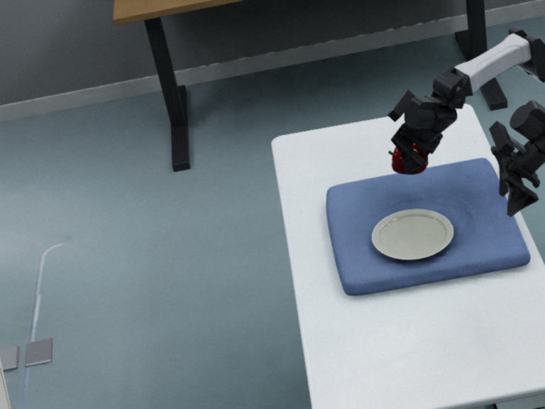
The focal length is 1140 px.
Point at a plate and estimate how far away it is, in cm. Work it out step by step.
Pixel: (403, 241)
Edges: (371, 234), (453, 234)
Size in pixels = 453 - 371 = 82 px
Real size: about 19.5 cm
Depth = focal length * real size / size in pixels = 1140 * 19.5 / 82 = 271.1 cm
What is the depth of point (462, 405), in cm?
234.2
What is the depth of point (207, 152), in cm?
467.6
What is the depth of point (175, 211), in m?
4.370
